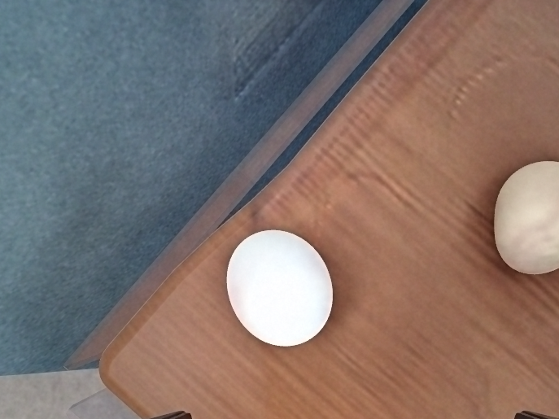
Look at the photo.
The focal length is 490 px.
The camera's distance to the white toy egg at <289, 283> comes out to 7.6 in.
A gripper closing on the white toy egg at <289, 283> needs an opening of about 1.7 in.
